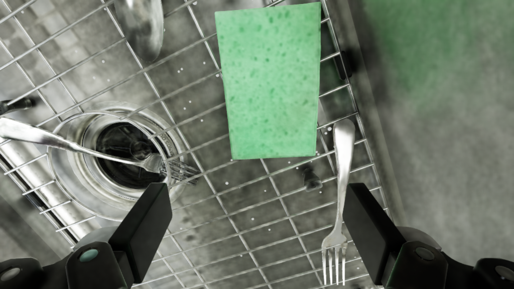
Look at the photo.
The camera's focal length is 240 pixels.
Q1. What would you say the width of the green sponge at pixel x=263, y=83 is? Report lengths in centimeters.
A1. ~7.6 centimeters

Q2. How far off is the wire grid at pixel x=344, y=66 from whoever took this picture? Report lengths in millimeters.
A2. ~202 millimeters

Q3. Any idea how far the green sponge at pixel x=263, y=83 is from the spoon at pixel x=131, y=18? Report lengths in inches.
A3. ~4.5 inches

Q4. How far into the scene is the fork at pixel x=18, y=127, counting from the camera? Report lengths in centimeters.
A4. ~22.6 centimeters

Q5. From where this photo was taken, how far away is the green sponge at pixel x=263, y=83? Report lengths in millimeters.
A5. ~192 millimeters

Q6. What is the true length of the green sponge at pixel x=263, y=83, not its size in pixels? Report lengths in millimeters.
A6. ~117 millimeters

